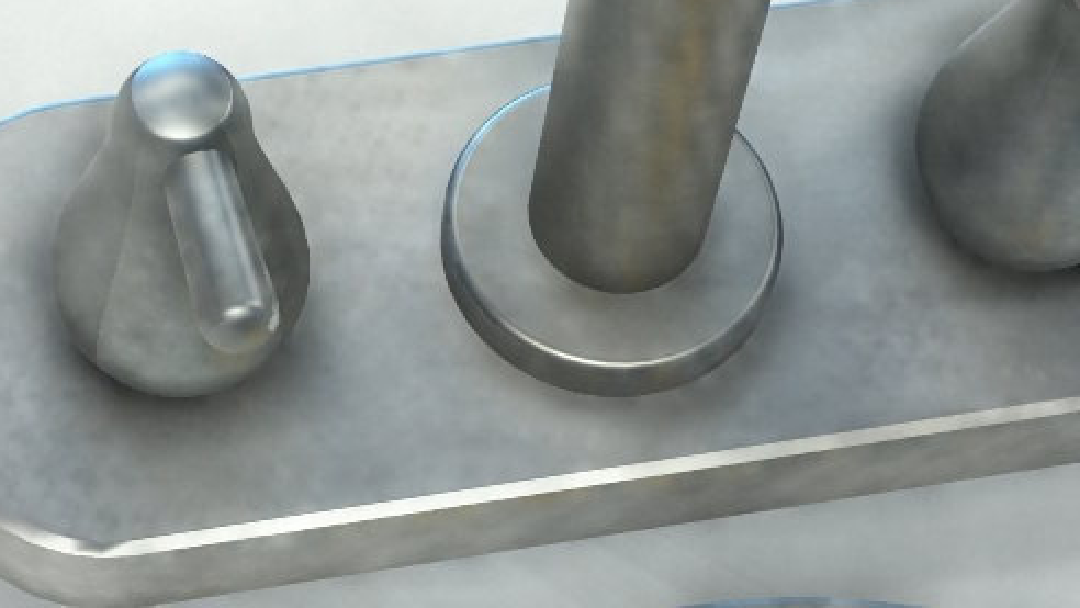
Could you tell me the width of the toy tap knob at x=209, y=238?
2.8cm

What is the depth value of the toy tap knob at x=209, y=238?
37.1cm

